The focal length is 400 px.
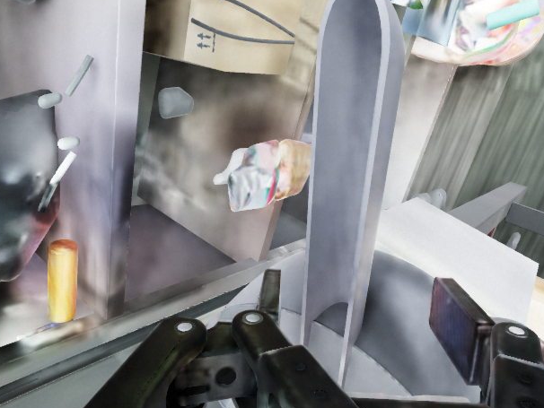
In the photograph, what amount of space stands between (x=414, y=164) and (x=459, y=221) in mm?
1048

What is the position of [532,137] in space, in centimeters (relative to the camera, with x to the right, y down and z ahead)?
(77.0, -19.6, 117.6)

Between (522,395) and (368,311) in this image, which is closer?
(522,395)

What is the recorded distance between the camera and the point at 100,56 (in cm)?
44.3

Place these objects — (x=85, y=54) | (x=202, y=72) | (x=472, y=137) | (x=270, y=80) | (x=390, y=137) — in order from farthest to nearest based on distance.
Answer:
1. (x=472, y=137)
2. (x=202, y=72)
3. (x=270, y=80)
4. (x=85, y=54)
5. (x=390, y=137)

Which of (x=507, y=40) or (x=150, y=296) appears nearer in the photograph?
(x=150, y=296)

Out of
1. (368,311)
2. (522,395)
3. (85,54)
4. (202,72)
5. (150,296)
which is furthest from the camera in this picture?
(202,72)

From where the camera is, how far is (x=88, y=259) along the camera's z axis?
0.56 meters

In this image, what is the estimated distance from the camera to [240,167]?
548 mm

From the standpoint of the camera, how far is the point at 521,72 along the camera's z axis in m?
1.18

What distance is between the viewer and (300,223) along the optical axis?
1.26m

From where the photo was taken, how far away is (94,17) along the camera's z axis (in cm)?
43.6

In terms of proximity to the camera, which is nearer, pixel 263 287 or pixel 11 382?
pixel 263 287

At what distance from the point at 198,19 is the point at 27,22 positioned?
0.22 m

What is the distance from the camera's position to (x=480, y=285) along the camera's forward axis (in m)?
0.26

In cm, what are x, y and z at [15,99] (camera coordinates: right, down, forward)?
(-31.1, -12.7, 49.7)

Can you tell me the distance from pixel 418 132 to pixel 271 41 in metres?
0.84

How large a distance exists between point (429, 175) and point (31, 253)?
118.8cm

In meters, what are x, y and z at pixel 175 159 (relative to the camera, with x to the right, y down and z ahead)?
(-0.224, -0.105, 0.945)

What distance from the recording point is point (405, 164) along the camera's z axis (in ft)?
4.51

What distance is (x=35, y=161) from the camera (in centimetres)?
51.1

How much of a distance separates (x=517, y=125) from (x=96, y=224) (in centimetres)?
120.1

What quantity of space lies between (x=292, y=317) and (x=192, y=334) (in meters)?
0.10
